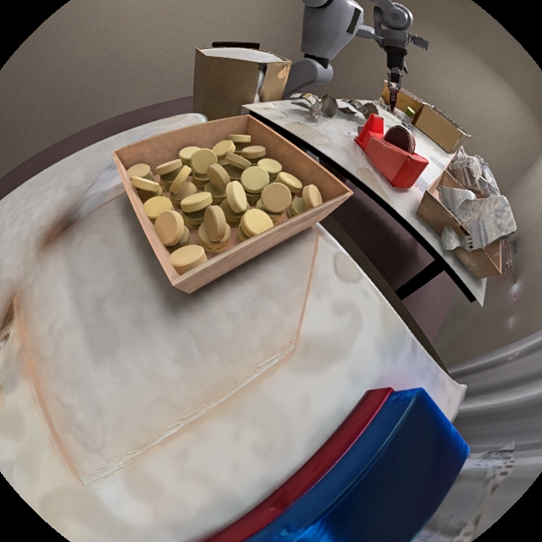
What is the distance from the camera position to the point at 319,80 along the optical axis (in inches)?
32.18

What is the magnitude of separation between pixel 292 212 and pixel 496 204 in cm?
41.3

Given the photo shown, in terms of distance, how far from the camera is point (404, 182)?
0.426m

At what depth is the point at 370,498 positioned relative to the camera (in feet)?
0.305

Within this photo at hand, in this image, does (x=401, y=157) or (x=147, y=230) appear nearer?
(x=147, y=230)

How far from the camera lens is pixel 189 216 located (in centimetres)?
24.7

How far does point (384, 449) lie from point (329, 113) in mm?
746

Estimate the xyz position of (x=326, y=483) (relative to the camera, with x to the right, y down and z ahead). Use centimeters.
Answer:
(4.2, 16.0, 12.0)

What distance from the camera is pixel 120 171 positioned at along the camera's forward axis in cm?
21.6

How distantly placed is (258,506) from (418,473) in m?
0.141

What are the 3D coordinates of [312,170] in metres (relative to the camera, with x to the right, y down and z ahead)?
(0.056, -0.137, 0.294)

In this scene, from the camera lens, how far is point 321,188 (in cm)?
29.4

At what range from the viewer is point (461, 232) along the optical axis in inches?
13.60

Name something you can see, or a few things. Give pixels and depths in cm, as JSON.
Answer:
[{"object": "red tape dispenser", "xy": [397, 164], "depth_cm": 40.8}, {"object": "brown tray", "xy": [445, 218], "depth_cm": 36.0}]

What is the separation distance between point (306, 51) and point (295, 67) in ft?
0.340

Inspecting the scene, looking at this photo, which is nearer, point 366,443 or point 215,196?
point 366,443

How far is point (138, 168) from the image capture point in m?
0.260
